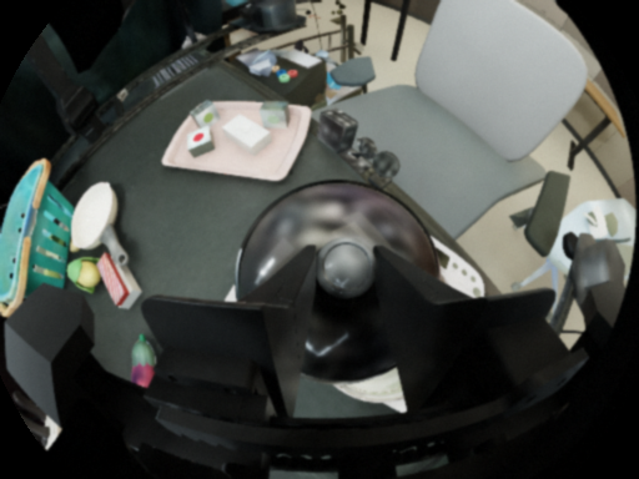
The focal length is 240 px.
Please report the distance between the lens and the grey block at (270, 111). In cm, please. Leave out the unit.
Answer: 30.1
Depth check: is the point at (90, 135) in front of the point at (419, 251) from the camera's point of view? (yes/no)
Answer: no
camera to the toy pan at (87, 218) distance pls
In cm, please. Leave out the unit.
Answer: 28.7
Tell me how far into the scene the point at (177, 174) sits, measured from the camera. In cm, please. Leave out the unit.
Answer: 31.5
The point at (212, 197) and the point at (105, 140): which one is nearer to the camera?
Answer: point at (212, 197)
